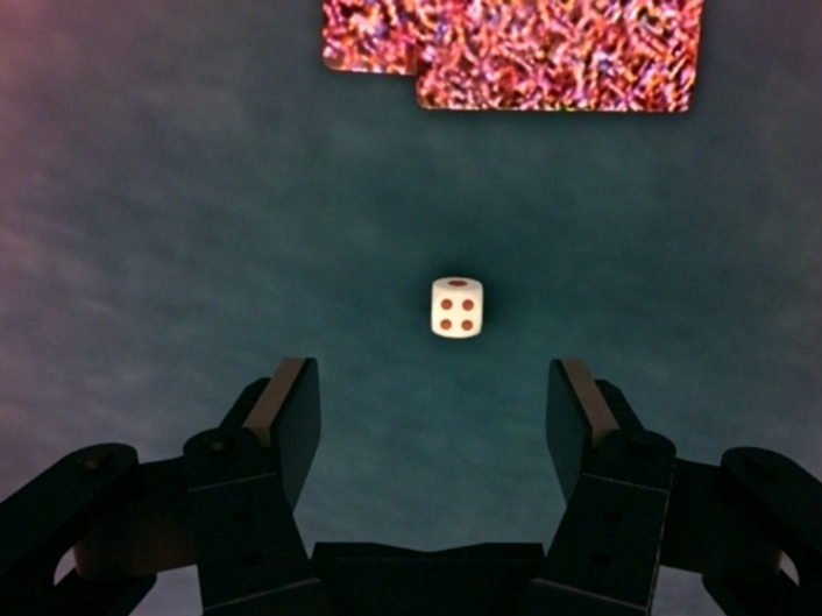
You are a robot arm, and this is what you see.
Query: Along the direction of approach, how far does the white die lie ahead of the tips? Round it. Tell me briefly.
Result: Still 7 centimetres.
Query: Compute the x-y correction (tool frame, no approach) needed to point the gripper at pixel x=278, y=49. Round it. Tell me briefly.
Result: 5 centimetres left and 8 centimetres up should do it.
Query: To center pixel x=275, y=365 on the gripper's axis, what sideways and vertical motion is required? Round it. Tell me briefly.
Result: You'd move 6 centimetres left and 3 centimetres down.
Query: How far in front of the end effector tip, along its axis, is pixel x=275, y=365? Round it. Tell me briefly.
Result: Roughly 9 centimetres.
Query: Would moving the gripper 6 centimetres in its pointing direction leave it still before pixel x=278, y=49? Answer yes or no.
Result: Yes
